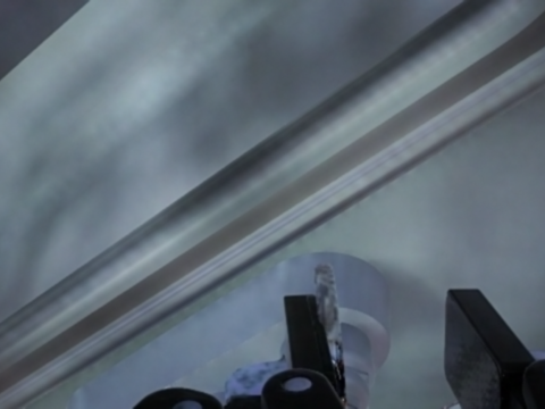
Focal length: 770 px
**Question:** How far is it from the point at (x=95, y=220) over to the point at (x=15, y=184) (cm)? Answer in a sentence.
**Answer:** It's about 8.3 cm.

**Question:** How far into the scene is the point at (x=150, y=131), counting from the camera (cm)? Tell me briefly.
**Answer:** Maybe 30.6 cm.

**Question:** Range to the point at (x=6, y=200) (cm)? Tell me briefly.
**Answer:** 35.7 cm or so.

